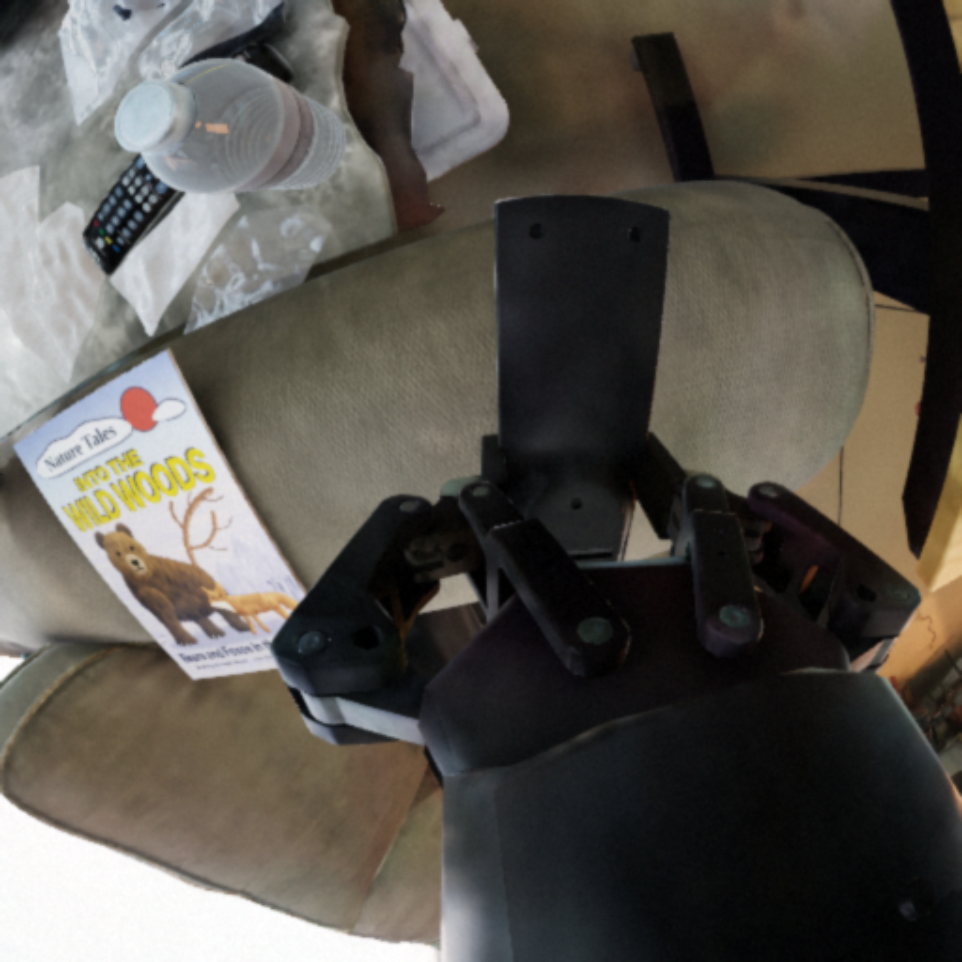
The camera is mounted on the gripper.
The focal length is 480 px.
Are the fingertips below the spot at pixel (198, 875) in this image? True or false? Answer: false
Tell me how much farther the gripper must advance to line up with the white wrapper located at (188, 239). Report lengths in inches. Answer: 6.7
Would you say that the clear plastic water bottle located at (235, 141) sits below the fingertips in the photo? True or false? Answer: false
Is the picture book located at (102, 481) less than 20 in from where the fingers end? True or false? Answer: true
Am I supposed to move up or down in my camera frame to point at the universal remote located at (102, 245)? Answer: up
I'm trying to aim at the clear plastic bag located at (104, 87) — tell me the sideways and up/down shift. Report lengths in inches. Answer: 12.3 to the left / 9.4 up
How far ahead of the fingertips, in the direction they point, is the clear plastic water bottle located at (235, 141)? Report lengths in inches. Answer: 1.0
